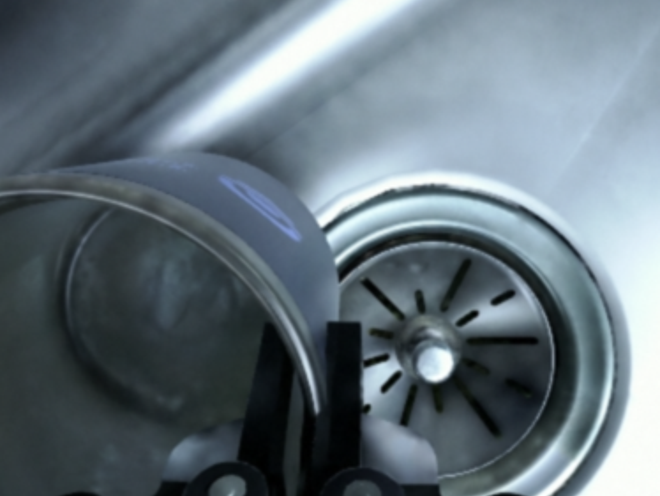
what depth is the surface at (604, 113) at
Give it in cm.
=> 19.7
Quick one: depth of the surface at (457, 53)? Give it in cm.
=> 19.9
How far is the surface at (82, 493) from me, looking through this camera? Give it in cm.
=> 9.4
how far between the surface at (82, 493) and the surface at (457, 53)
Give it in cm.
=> 16.0
